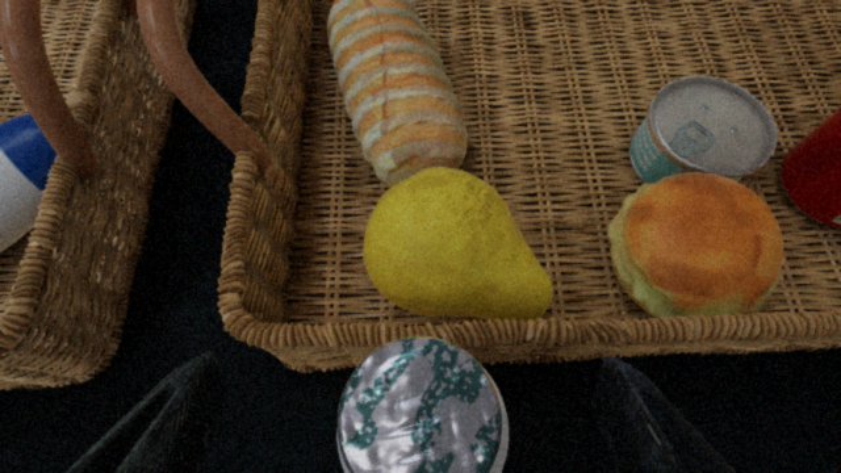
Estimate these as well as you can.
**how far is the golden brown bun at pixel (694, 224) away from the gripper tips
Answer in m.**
0.153

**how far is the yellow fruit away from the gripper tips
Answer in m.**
0.080

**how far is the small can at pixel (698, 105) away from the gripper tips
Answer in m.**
0.225

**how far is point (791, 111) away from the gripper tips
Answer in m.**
0.304

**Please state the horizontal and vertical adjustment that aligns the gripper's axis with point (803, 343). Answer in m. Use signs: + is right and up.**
0.177, -0.066

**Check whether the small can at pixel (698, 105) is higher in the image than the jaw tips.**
yes

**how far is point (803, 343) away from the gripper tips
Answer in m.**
0.210

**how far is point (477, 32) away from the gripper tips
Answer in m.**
0.268

